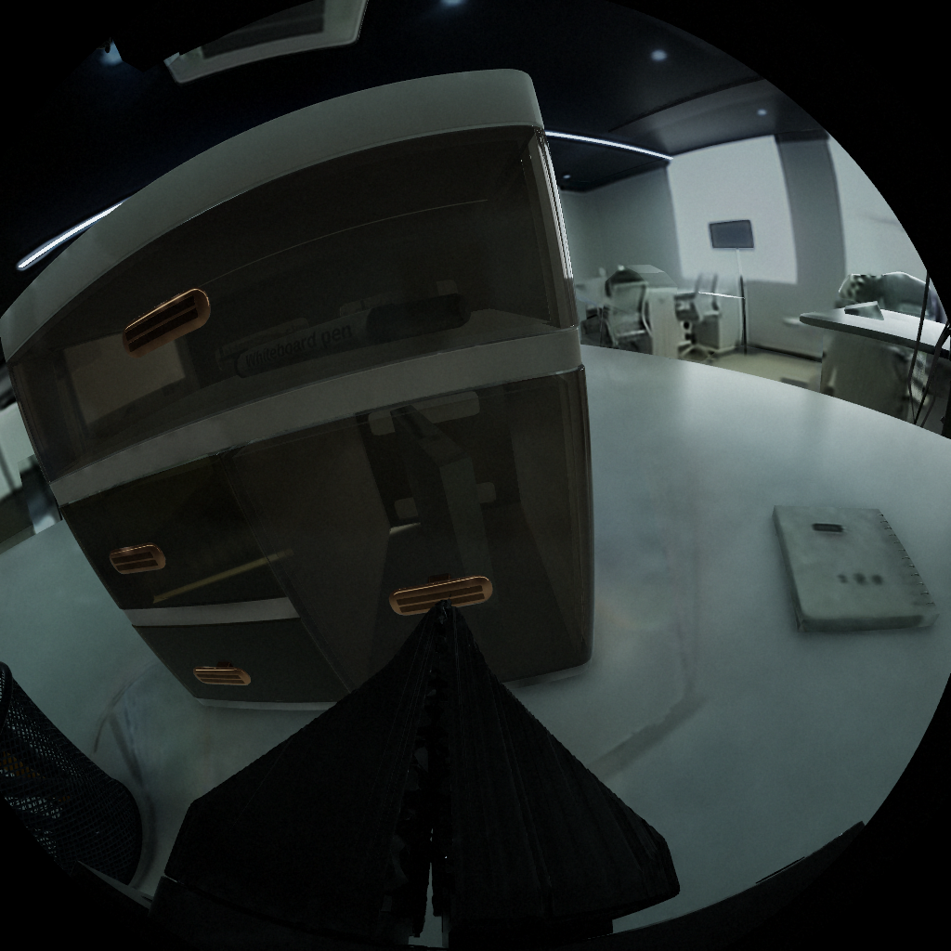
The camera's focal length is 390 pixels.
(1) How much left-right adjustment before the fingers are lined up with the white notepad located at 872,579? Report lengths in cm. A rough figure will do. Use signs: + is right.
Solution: +23
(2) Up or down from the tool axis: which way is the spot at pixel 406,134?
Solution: up
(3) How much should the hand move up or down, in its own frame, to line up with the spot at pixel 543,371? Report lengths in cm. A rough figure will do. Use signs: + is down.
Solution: -6
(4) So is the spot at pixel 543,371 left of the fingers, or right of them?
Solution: right
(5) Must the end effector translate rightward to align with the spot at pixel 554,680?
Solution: yes
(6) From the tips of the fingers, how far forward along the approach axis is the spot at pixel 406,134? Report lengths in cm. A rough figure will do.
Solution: 2
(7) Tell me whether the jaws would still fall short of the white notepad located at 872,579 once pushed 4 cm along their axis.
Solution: no
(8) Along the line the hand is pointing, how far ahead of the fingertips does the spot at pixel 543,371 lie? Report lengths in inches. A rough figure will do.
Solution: 1
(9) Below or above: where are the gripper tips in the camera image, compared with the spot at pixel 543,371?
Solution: below
